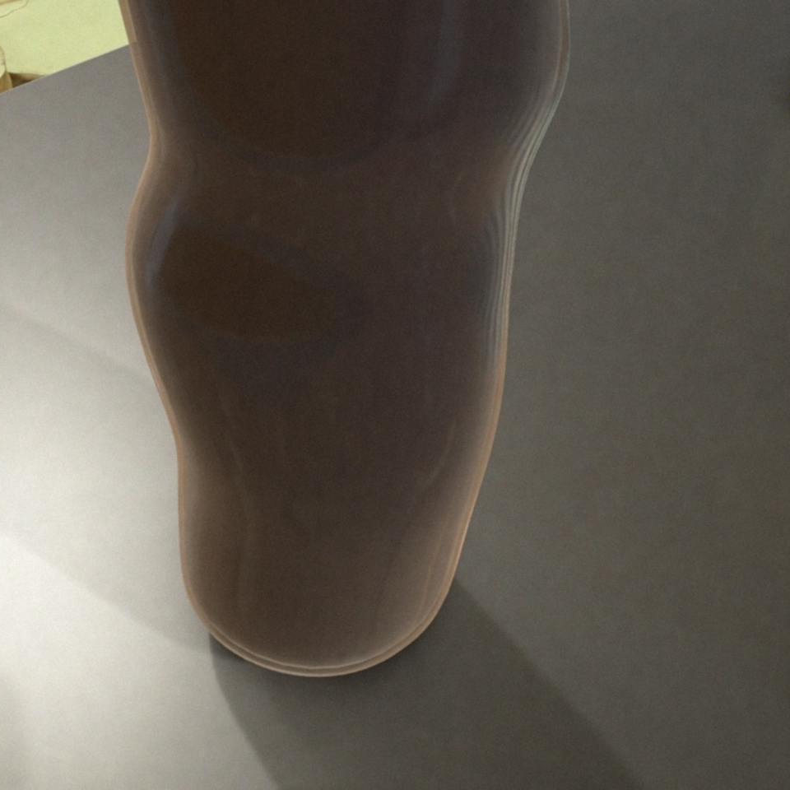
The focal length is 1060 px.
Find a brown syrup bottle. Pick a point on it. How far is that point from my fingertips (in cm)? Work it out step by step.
Where the fingertips would meet: pixel (376, 651), depth ≈ 13.3 cm
Brown syrup bottle: pixel (371, 235), depth ≈ 17.2 cm
Ahead = object depth - fingertip depth = 17.2 - 13.3 = 3.9 cm
Right of the fingertips ≈ 0.1 cm
Down from the fingertips ≈ -5.8 cm
Total distance = √(ahead² + right² + down²) = √(3.9² + 0.1² + (-5.8)²) = 7.0 cm
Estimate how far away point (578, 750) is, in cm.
26.9
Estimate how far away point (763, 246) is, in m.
0.435
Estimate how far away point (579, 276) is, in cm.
42.0
